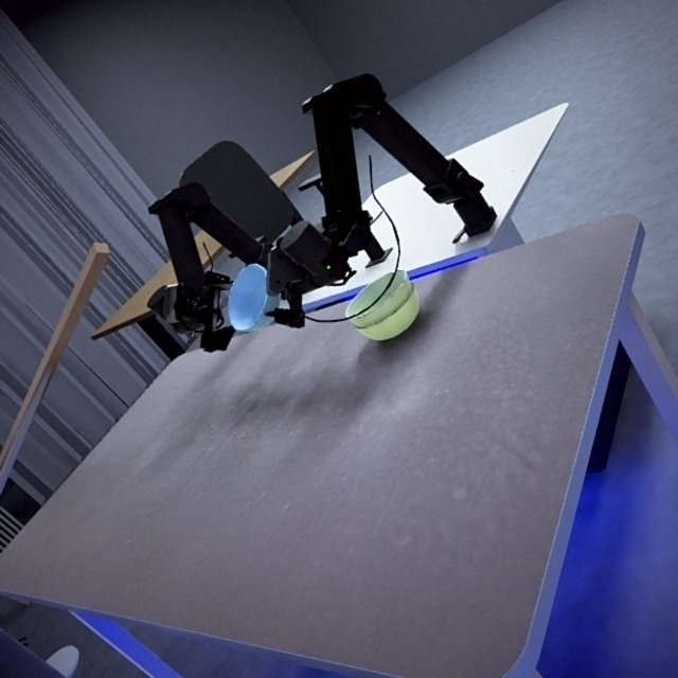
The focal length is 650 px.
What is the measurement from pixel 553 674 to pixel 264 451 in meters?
0.781

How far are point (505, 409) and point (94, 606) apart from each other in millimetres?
749

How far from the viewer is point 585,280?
0.950 meters

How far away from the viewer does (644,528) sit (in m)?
1.467

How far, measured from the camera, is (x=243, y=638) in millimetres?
786

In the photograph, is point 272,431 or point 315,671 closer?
point 272,431

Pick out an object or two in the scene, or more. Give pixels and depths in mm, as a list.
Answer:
- green bowl (406, 317): 1136 mm

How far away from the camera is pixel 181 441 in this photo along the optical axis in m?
1.407

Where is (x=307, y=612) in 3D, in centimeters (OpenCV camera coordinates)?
(-3.6, 31.9, 75.3)

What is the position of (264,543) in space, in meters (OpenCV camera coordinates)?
(-0.106, 0.290, 0.915)

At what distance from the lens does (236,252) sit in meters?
1.638

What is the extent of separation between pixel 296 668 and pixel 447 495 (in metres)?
1.252

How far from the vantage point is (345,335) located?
1322mm

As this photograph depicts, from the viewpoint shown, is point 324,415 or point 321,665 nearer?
point 321,665

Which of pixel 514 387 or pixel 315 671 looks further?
pixel 315 671

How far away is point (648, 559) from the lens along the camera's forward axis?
140.2 cm

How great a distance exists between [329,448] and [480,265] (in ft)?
1.495

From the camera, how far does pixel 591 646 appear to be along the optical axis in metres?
1.329
